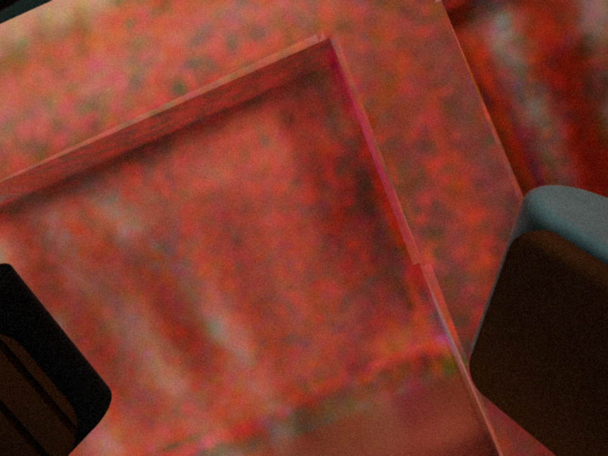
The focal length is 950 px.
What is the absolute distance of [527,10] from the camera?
0.139 meters

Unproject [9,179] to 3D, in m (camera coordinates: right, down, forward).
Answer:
(-0.041, -0.007, 0.132)

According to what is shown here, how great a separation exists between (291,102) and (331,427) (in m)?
0.049

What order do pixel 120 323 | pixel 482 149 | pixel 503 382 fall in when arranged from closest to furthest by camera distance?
pixel 503 382, pixel 482 149, pixel 120 323

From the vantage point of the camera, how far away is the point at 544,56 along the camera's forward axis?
5.46 inches

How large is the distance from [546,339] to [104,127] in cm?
6.8

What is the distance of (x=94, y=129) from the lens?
129 mm

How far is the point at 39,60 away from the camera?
0.130m

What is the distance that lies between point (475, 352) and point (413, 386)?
45 mm

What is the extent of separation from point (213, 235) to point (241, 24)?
33 millimetres

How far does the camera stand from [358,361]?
0.141 meters

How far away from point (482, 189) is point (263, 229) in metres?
0.036

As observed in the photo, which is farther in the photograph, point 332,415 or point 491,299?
point 332,415

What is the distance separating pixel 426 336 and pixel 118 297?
47mm

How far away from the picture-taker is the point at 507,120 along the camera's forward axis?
13.9cm

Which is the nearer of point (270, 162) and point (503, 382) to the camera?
point (503, 382)

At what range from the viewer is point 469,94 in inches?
4.88

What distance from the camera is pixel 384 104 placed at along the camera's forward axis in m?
0.125

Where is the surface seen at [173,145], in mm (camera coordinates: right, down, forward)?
(-20, -12, 145)

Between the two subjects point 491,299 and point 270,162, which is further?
point 270,162

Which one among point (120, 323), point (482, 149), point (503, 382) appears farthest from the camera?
point (120, 323)

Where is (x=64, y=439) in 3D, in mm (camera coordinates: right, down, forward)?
(-26, 23, 103)

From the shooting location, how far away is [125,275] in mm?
145
